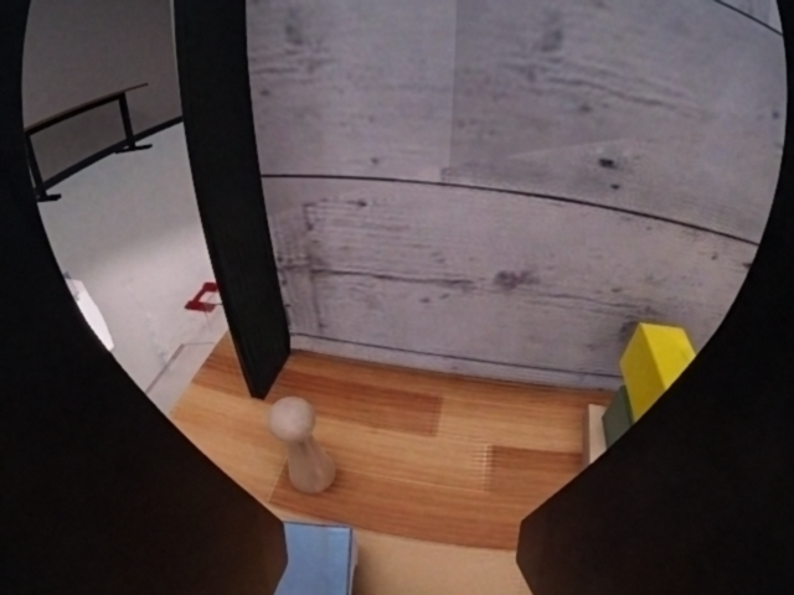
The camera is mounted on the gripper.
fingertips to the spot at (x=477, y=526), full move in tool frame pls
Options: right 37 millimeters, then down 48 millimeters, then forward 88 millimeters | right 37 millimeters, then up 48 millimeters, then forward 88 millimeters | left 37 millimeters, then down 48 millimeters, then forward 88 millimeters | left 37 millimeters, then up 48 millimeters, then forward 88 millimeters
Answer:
right 37 millimeters, then down 48 millimeters, then forward 88 millimeters
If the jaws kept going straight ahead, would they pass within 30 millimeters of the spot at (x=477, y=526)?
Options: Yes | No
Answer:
No
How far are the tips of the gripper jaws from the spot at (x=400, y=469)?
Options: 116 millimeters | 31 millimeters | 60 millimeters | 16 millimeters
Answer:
116 millimeters
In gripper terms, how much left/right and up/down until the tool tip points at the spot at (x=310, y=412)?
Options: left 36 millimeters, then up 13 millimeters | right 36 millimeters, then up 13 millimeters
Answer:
left 36 millimeters, then up 13 millimeters
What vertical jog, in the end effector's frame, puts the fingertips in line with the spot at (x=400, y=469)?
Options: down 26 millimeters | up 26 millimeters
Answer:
down 26 millimeters
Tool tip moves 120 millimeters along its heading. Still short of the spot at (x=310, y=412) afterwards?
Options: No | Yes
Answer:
No
